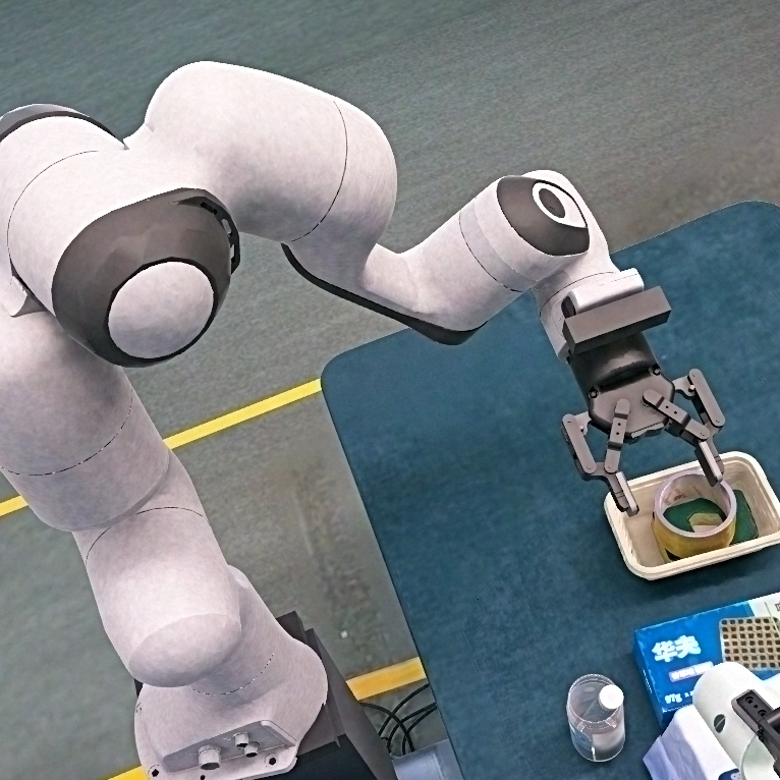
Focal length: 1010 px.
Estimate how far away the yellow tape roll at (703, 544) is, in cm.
108.5
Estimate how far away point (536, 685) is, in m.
1.118
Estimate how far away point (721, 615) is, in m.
1.071
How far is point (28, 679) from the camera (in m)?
2.094
